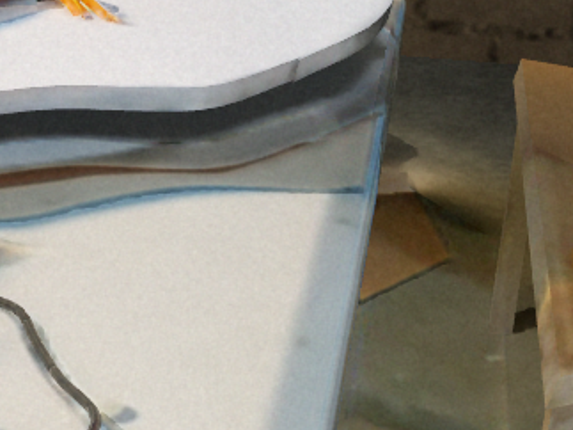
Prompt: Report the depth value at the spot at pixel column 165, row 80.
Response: 0.60 meters

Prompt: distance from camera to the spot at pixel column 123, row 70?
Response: 0.61 meters

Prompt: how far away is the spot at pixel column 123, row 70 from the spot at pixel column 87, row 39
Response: 0.05 meters

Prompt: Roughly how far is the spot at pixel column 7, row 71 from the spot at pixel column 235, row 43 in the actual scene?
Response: 0.12 meters

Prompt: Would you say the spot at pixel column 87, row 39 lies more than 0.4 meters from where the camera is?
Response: yes

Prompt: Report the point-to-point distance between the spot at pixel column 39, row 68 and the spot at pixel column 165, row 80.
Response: 0.06 meters

